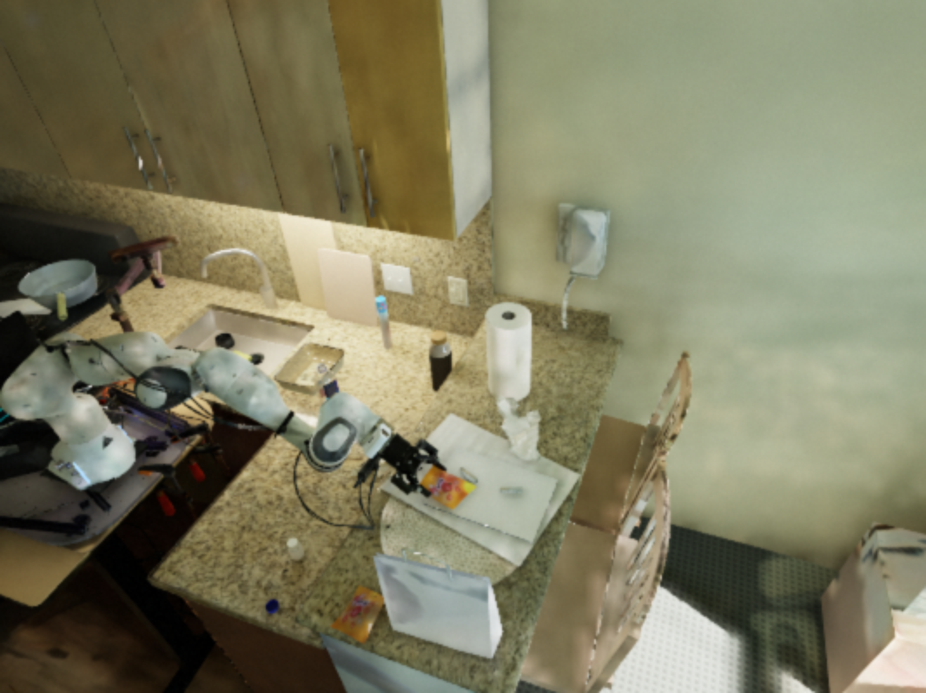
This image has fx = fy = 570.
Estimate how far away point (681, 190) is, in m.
1.612
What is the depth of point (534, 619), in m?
1.244
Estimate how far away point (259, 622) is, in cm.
135.3
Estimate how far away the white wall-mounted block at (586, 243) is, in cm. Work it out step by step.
Actual span ~ 20.5 cm
Opposite edges: (583, 274), (590, 210)
Span in the image = sqrt((590 - 583)**2 + (274 - 210)**2) = 64 px
Depth = focal length * actual span / span in the image = 570 * 20.5 / 64 = 182.6 cm
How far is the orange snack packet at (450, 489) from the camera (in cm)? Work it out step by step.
Actual span ~ 11.8 cm
Opposite edges: (424, 477), (465, 497)
Span in the image = sqrt((465 - 424)**2 + (497 - 477)**2) = 46 px
Depth = focal length * actual span / span in the image = 570 * 11.8 / 46 = 146.2 cm
